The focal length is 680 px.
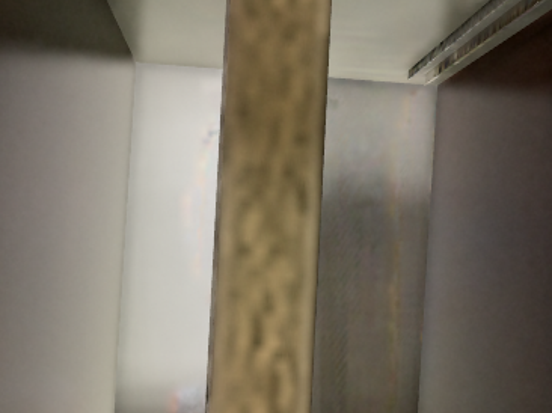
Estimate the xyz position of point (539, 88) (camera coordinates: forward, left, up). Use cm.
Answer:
(37.4, -14.2, 6.4)

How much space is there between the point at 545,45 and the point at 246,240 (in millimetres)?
316

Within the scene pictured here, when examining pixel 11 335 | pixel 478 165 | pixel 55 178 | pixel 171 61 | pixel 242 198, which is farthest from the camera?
pixel 171 61

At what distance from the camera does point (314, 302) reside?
4.21 inches

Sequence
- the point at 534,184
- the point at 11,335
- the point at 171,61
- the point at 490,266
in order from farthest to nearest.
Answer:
the point at 171,61 → the point at 490,266 → the point at 534,184 → the point at 11,335

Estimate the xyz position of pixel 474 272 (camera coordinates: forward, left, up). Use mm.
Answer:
(444, -128, -43)

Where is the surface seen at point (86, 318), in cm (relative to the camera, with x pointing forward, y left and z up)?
(37.9, 10.7, -6.3)

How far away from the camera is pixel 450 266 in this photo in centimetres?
48.9

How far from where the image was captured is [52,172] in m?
0.281

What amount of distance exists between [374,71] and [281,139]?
0.425 metres

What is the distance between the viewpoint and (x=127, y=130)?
1.646 feet

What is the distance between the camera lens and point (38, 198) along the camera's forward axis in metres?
0.262

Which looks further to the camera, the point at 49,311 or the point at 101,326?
the point at 101,326

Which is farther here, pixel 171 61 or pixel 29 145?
pixel 171 61

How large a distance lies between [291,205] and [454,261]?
396mm

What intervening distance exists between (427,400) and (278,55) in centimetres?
45.8

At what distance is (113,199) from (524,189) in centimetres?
25.7

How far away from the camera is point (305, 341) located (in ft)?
0.349

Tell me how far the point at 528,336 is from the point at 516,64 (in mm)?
158

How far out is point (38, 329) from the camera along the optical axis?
0.272 metres

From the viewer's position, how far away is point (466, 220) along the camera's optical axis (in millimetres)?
464

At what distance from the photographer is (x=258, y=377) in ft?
0.346

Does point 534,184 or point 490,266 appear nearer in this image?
point 534,184
